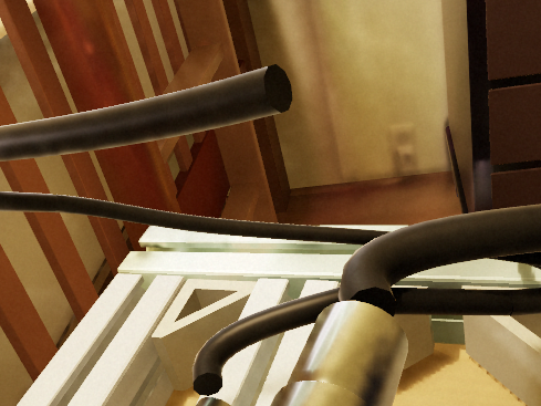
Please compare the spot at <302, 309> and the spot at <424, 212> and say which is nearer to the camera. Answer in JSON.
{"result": "spot at <302, 309>"}
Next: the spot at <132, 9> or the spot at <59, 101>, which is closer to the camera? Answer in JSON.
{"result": "spot at <59, 101>"}
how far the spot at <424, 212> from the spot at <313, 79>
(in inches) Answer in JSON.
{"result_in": 17.0}
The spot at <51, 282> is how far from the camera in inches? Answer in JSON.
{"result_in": 29.5}
